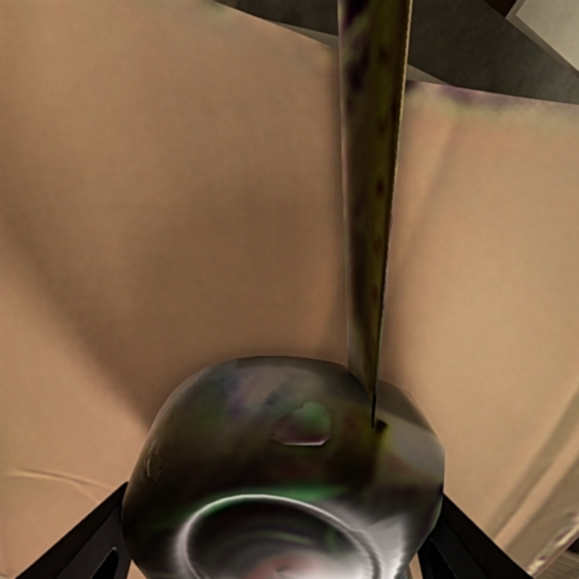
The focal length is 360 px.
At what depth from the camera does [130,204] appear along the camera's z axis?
0.083m

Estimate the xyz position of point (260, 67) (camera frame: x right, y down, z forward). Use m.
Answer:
(-0.006, -0.046, 0.073)

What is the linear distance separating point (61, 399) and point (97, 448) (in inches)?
0.85

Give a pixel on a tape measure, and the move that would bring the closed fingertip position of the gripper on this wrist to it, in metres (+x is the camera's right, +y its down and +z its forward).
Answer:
(283, 476), offset (0.003, -0.020, -0.029)

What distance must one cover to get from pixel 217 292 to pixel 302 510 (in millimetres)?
54

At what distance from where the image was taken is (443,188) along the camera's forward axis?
8.2 cm

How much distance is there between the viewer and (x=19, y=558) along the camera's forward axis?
0.143 meters

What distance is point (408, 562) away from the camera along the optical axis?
0.078m

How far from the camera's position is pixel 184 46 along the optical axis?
7.2 cm

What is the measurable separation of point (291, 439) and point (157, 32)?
8.7cm

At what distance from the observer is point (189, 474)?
76mm

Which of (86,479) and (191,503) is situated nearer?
(191,503)

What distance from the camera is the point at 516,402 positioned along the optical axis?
10.2cm

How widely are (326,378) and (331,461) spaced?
18 mm

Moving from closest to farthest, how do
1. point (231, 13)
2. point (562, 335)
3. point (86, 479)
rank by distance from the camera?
point (231, 13) < point (562, 335) < point (86, 479)

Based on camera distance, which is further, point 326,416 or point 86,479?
point 86,479

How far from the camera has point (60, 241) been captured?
0.087 metres

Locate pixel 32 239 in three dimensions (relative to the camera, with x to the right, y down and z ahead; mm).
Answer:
(-63, -12, 87)
